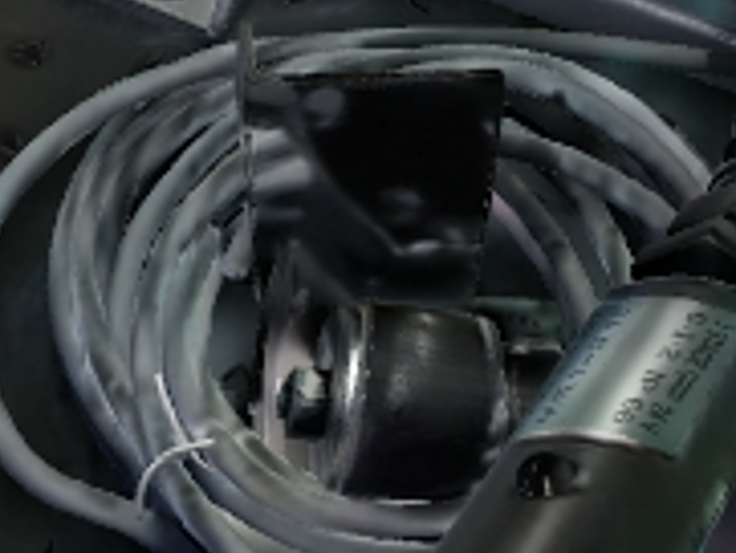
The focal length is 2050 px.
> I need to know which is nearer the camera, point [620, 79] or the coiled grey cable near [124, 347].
coiled grey cable near [124, 347]
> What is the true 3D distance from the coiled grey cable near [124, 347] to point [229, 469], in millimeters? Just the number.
35
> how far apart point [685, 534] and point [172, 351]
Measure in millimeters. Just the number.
100
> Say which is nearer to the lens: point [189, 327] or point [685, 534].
point [685, 534]
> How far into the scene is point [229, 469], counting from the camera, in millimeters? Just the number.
320
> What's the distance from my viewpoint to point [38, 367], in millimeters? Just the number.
362
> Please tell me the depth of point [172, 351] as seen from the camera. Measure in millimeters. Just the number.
333
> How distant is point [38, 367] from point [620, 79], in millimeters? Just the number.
138
